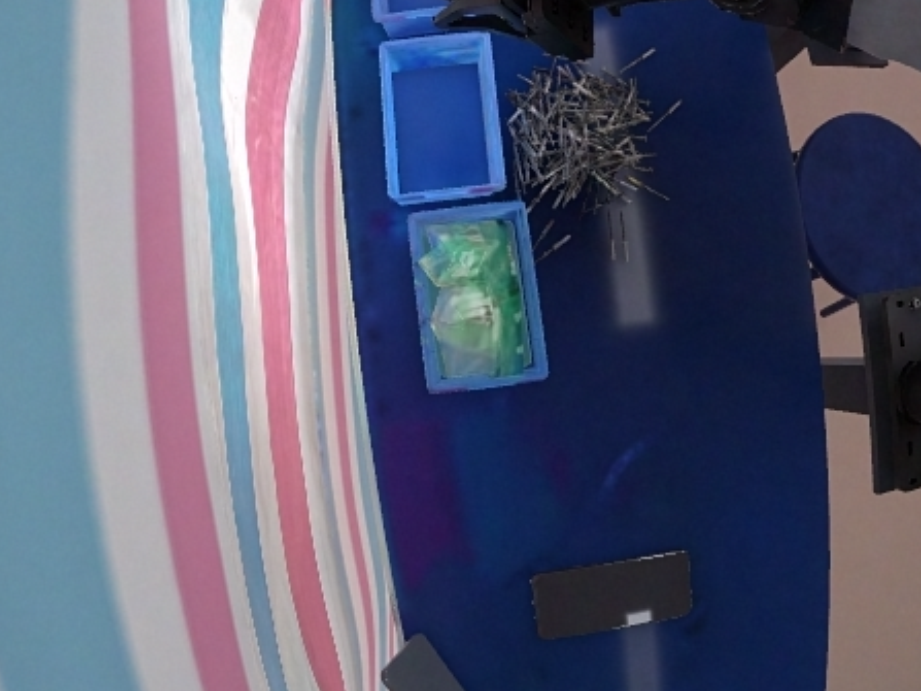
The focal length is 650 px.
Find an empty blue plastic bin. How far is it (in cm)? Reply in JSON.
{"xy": [450, 102], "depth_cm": 57.7}
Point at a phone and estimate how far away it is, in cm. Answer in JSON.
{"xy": [555, 595], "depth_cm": 54.5}
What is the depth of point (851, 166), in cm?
91.7
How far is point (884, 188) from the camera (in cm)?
91.9
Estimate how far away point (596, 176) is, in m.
0.577
